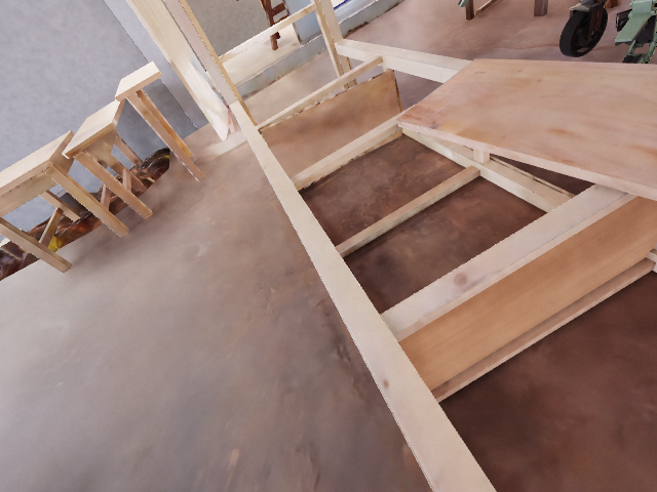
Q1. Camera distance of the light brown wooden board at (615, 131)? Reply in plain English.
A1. About 0.442 meters from the camera.

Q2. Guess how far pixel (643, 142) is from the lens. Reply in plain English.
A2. Its depth is about 0.412 meters.

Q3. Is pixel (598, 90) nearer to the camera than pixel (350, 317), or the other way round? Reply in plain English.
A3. The closer one is pixel (350, 317).

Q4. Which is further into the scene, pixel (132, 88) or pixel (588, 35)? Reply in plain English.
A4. That's pixel (132, 88).

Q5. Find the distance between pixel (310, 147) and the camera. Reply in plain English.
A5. Roughly 1.152 meters from the viewpoint.

